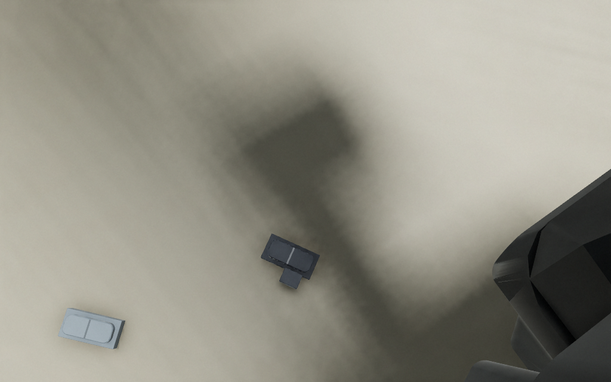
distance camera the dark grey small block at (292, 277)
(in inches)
5.2
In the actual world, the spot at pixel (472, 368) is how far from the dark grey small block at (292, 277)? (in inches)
4.2
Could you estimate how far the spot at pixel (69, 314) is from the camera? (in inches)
5.1
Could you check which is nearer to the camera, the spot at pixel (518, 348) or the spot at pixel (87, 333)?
spot at pixel (518, 348)
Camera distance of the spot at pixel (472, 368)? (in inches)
1.0
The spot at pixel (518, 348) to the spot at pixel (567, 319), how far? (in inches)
2.8
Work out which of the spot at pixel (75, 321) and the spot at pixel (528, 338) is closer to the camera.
spot at pixel (528, 338)
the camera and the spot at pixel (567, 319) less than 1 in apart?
no
